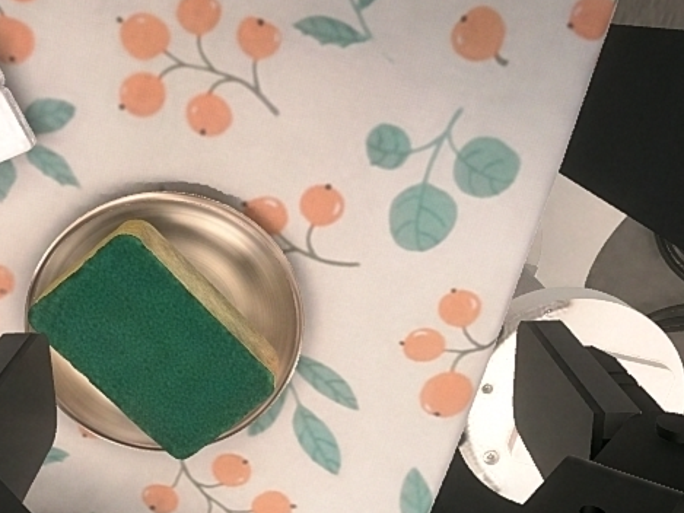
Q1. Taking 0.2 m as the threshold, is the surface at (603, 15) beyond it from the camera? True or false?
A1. True.

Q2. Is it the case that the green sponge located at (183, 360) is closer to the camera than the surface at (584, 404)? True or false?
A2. False.

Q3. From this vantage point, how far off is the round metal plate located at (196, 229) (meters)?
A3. About 0.386 m from the camera.

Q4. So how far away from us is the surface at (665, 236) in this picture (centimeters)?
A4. Close to 56.1 cm.

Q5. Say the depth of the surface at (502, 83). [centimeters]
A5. It's about 38.1 cm away.

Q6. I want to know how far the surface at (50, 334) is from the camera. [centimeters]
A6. The surface at (50, 334) sits about 36.7 cm away.

